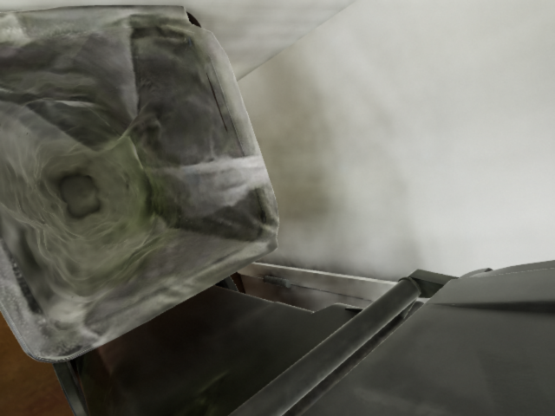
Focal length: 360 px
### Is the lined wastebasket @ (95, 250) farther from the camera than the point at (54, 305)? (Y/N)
Y

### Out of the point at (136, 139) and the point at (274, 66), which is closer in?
point at (136, 139)

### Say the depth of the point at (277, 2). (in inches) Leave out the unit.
21.8

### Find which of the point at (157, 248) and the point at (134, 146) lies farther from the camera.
point at (134, 146)

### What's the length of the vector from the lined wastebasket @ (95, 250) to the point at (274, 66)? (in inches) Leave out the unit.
22.5

